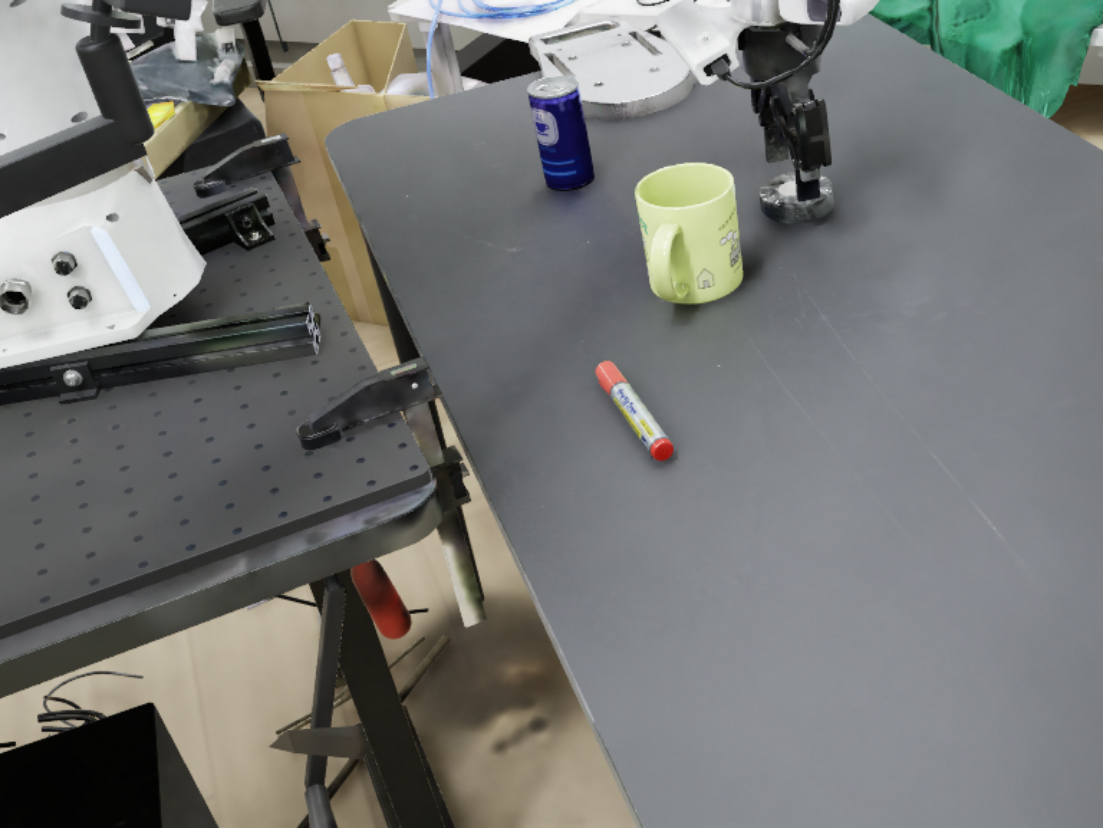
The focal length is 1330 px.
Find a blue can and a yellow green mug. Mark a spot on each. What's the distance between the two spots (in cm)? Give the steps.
Blue can: at (575, 163), depth ~ 136.5 cm
Yellow green mug: at (687, 273), depth ~ 115.2 cm
Difference in the image plane ~ 18.0 cm
Depth difference = 136.5 - 115.2 = 21.3 cm
Distance = sqrt(difference in the image plane**2 + depth difference**2) = sqrt(18.0**2 + 21.3**2) = 27.9 cm
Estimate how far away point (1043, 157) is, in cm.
132.5
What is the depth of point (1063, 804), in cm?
71.6
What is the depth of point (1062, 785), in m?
0.726
